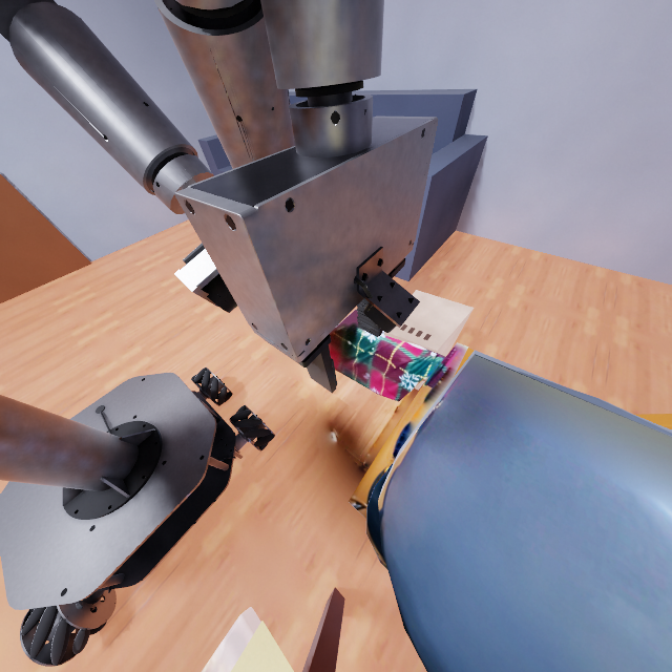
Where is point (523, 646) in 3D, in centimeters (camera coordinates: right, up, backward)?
(19.7, -32.6, -23.9)

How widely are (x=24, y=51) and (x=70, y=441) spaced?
0.666 m

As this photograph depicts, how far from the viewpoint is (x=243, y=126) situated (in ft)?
0.441

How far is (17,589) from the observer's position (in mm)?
516

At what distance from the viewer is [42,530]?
22.90 inches

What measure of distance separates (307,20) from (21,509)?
114.8cm

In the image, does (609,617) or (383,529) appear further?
(383,529)

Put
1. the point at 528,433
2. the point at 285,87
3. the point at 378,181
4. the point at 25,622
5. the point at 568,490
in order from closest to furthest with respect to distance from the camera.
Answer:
the point at 285,87
the point at 378,181
the point at 568,490
the point at 528,433
the point at 25,622

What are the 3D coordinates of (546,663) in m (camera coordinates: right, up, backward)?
(0.214, -0.333, -0.232)

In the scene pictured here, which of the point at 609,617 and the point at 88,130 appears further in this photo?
the point at 609,617

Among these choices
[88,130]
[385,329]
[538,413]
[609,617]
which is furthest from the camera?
[538,413]

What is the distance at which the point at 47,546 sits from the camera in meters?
0.561

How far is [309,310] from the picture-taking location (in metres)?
0.115

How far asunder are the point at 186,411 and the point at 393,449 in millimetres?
670

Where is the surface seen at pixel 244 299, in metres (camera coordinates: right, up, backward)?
(-0.047, 0.019, -0.117)

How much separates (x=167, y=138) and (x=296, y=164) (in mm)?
210

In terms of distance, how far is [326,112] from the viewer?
0.286ft

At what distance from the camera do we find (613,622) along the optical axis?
22.4 centimetres

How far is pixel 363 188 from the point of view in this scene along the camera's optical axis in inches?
4.19

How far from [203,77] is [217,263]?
95mm

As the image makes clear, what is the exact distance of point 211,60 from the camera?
0.105m

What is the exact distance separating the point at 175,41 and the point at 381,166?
110 mm
